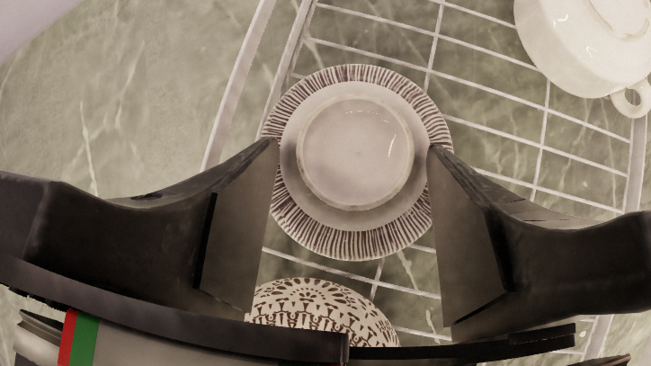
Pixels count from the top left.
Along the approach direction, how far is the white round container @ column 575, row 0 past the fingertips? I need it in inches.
3 in
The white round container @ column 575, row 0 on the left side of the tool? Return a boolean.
false
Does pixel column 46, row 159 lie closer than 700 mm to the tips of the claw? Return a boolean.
true
